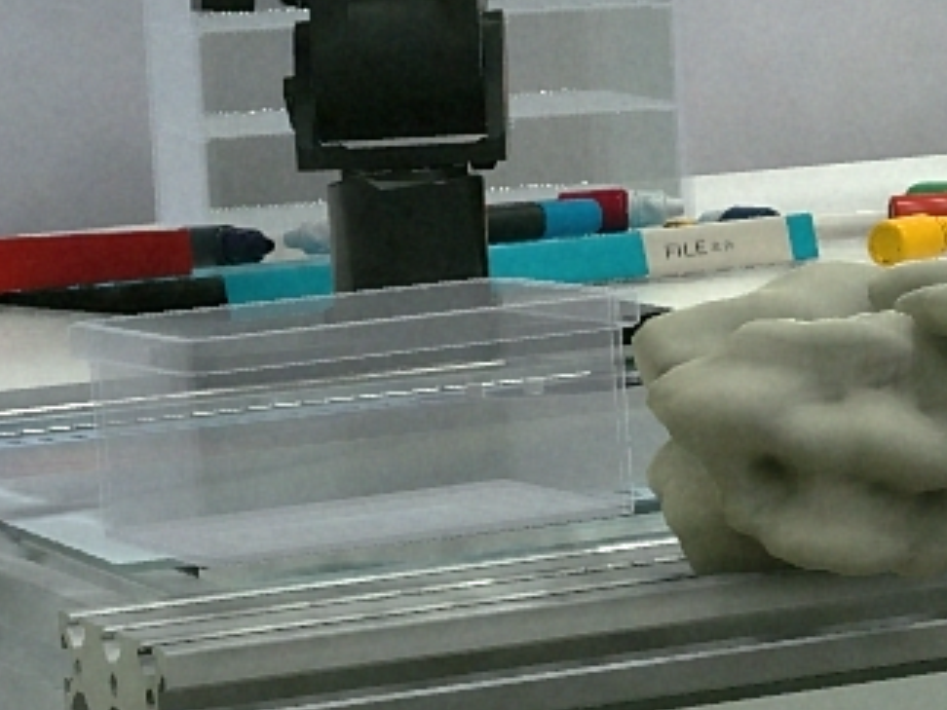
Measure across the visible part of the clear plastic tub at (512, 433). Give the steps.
Physical span ≈ 15.2 cm
Edge pixels: (96, 449), (625, 393)
Span in the image = √((625 − 96)² + (449 − 393)²) = 532 px
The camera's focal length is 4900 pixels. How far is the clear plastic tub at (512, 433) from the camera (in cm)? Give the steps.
Depth = focal length × physical span ÷ span in the image = 4900 × 15.2 ÷ 532 = 140.0 cm
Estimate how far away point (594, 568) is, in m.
1.37
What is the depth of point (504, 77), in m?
1.91
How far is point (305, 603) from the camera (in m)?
1.34
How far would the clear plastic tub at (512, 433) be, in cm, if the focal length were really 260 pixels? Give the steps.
Depth = focal length × physical span ÷ span in the image = 260 × 15.2 ÷ 532 = 7.4 cm
